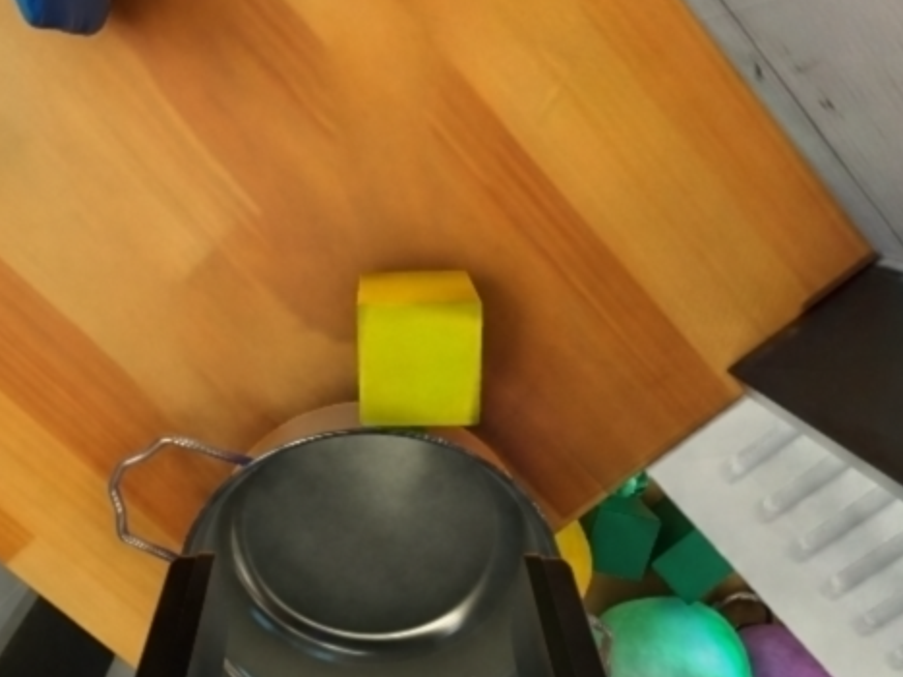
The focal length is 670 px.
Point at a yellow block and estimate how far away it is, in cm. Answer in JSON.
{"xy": [405, 323], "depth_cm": 15.1}
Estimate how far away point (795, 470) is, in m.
0.19
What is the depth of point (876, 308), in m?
0.16
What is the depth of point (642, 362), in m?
0.18
